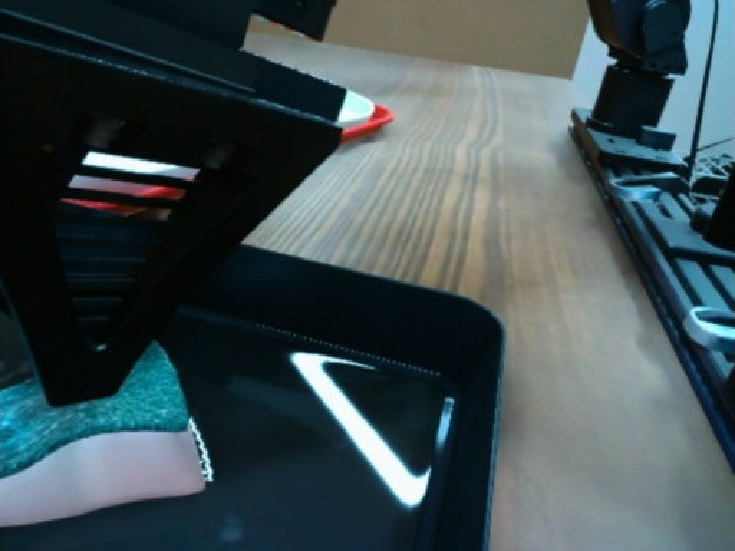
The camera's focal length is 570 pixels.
For this image, determine the depth of the spot at x=69, y=155. Use m. Reply in plain English. -> Looking through the camera, the spot at x=69, y=155 is about 0.176 m away.
Quick check: how far is the spot at x=283, y=144 from the spot at x=731, y=401 (m)? Reply in plain English. -> The spot at x=283, y=144 and the spot at x=731, y=401 sit about 0.217 m from each other.
Checking: how far is the spot at x=662, y=191 from my camera right now (m)? Reply in plain English. -> The distance between the camera and the spot at x=662, y=191 comes out to 0.460 m.
If you stretched a string from the spot at x=662, y=191 straight to the spot at x=451, y=534, how long would it be (m)? Reply in plain English. -> The vector from the spot at x=662, y=191 to the spot at x=451, y=534 has a length of 0.399 m.
Need depth of the spot at x=731, y=401 from the camera. Use m. Reply in plain English. -> The spot at x=731, y=401 is at a depth of 0.230 m.
Guess how far the spot at x=451, y=534 is from the lens. Use m. Reply in plain English. -> Seen from the camera, the spot at x=451, y=534 lies at a depth of 0.153 m.
distance from camera to the spot at x=283, y=144 (m)? Reply in plain English. -> The camera is separated from the spot at x=283, y=144 by 0.107 m.
